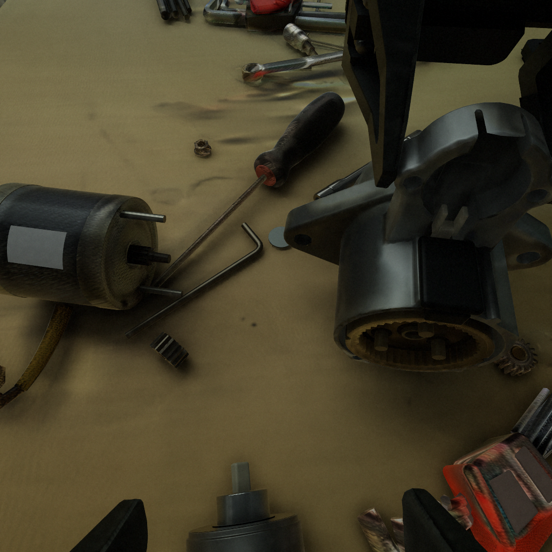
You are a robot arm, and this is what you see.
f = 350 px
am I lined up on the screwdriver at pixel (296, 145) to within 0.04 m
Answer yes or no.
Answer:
no
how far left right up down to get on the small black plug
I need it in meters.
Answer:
right 0.067 and up 0.045
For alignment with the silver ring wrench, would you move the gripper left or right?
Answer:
left
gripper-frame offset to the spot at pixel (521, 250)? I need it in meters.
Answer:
right 0.123, up 0.039 and forward 0.105
